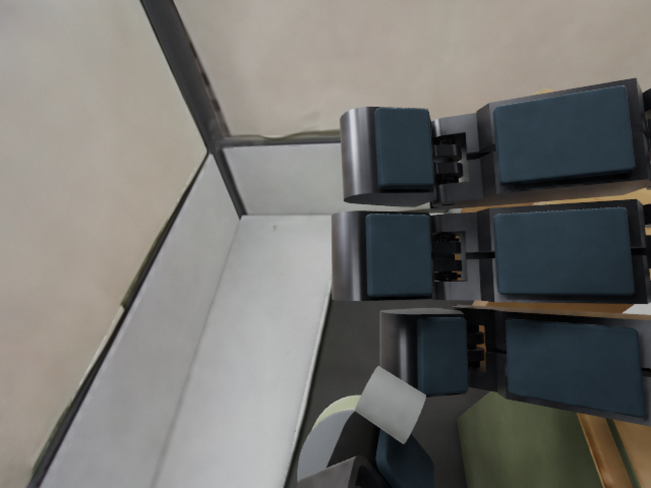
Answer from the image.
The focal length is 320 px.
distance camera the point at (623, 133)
Approx. 79 mm
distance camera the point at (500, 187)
Approx. 89 mm
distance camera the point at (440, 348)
Approx. 95 mm
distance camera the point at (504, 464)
Approx. 205 mm
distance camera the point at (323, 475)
Approx. 78 mm
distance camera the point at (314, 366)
Approx. 349 mm
